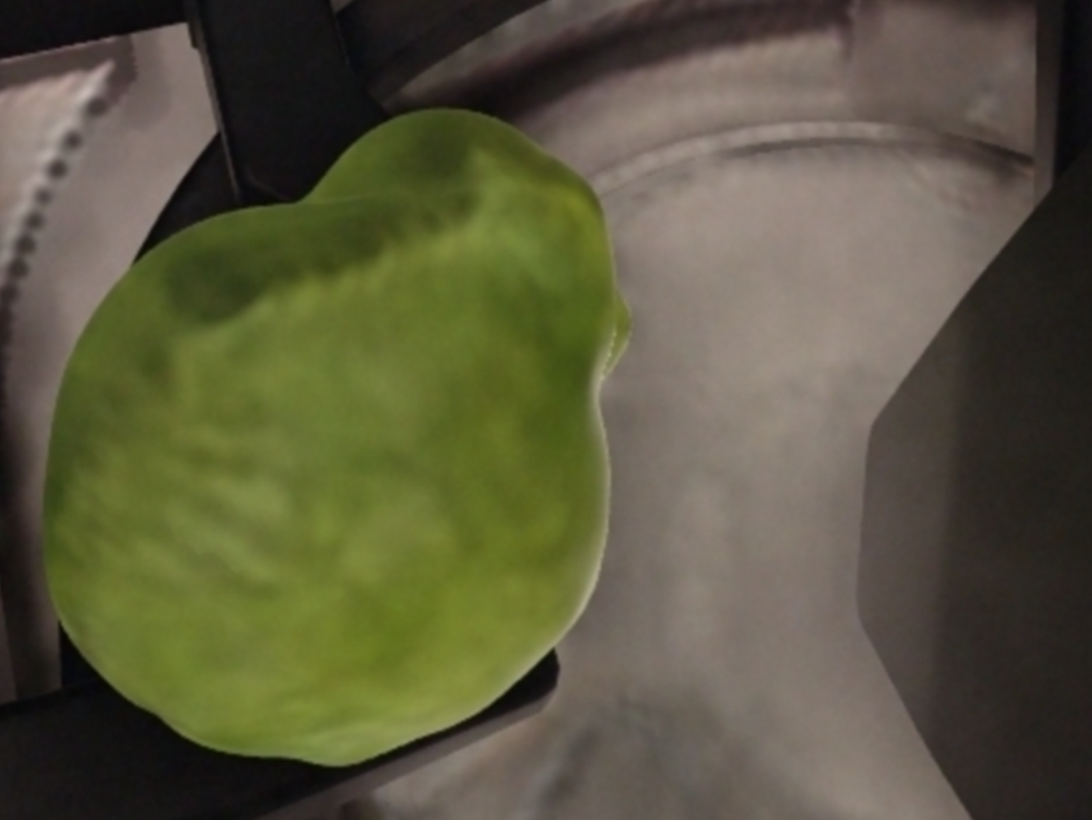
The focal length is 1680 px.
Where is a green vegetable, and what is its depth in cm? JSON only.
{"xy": [273, 530], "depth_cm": 7.6}
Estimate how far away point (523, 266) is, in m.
0.086
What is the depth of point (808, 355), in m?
0.123
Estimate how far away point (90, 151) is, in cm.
13.8
